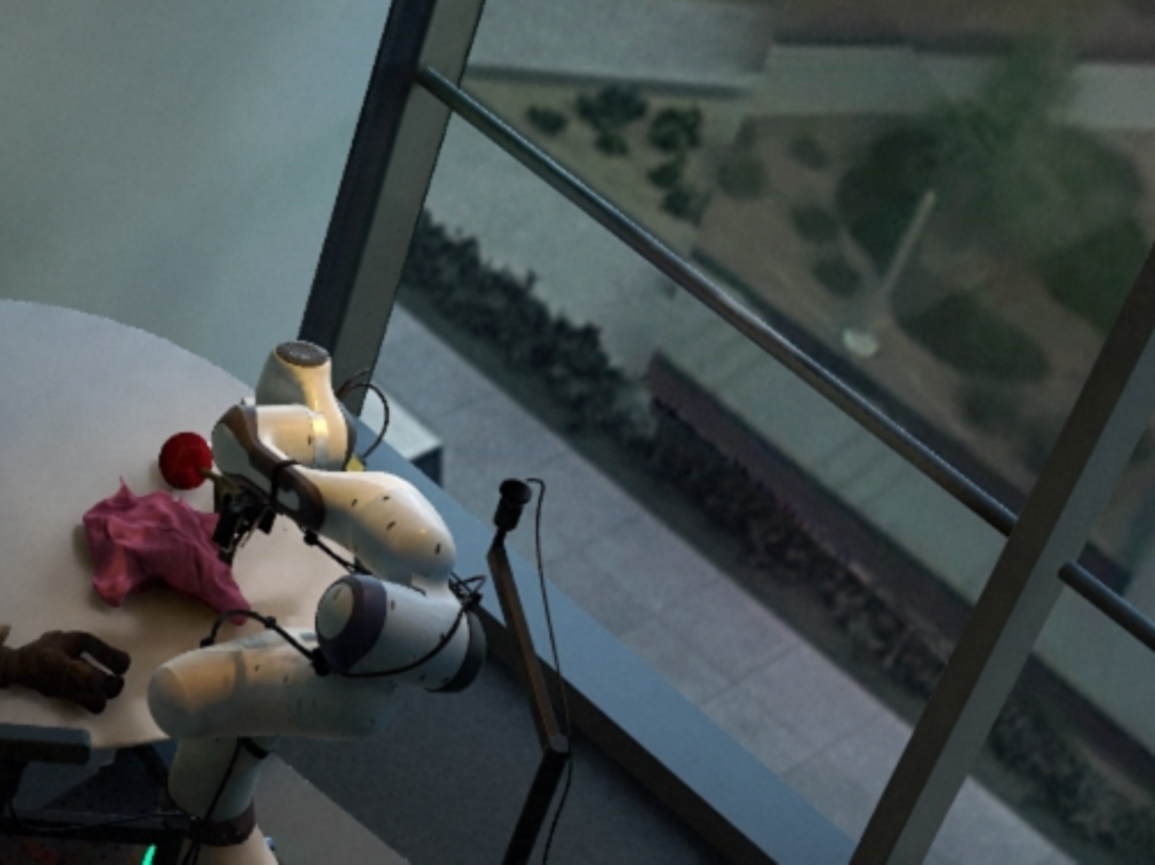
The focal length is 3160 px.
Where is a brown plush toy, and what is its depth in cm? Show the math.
Pixel: (33, 666)
Edge pixels: (45, 697), (52, 630)
Size in the image = sqrt((52 - 45)^2 + (697 - 630)^2) = 67 px
True size: about 9.1 cm
Distance from the camera = focal length * true size / size in the image = 3160 * 9.1 / 67 = 429.2 cm
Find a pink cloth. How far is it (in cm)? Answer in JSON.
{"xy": [123, 530], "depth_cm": 429.4}
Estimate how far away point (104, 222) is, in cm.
537.5
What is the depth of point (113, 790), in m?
4.301
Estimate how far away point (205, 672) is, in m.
3.902
